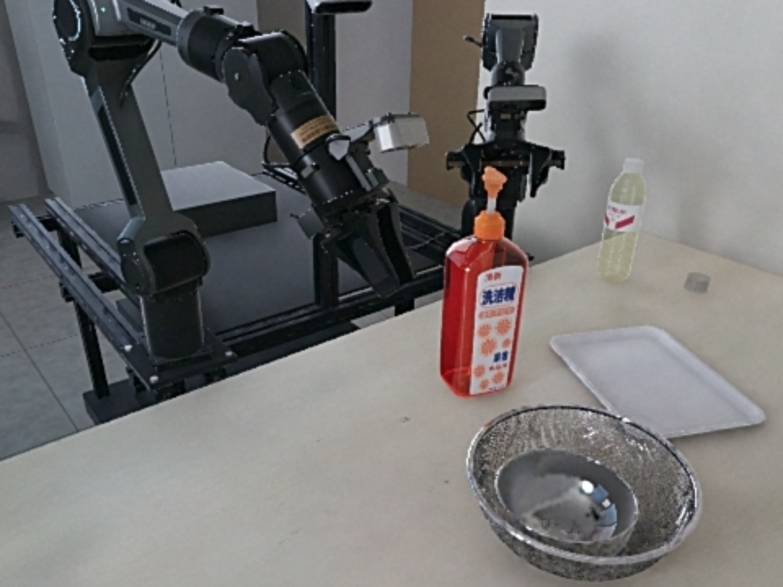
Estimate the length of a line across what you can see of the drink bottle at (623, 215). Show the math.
Actual span ≈ 21.8 cm
Edges: (610, 281), (635, 158)
Span in pixels = √((635 - 610)² + (281 - 158)²) = 126 px
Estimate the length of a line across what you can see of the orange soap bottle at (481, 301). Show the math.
Actual span ≈ 28.8 cm
Edges: (471, 396), (496, 171)
Span in pixels = √((496 - 471)² + (396 - 171)²) = 226 px
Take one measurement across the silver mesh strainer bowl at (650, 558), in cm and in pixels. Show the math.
Actual span ≈ 21.4 cm
Edges: (468, 454), (693, 529)
Span in pixels = √((693 - 468)² + (529 - 454)²) = 237 px
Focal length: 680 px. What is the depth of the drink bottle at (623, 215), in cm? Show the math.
Depth = focal length × actual span / span in pixels = 680 × 21.8 / 126 = 117.7 cm
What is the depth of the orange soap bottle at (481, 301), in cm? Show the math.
Depth = focal length × actual span / span in pixels = 680 × 28.8 / 226 = 86.7 cm
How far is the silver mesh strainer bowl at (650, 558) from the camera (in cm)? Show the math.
Depth = focal length × actual span / span in pixels = 680 × 21.4 / 237 = 61.4 cm
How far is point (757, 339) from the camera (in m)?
1.05
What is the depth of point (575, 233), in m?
1.60
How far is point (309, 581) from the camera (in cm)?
63.2
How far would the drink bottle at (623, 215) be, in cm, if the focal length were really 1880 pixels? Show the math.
Depth = focal length × actual span / span in pixels = 1880 × 21.8 / 126 = 325.3 cm
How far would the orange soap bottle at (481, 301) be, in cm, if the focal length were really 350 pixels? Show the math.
Depth = focal length × actual span / span in pixels = 350 × 28.8 / 226 = 44.6 cm
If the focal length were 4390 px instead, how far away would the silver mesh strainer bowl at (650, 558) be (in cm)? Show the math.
Depth = focal length × actual span / span in pixels = 4390 × 21.4 / 237 = 396.4 cm
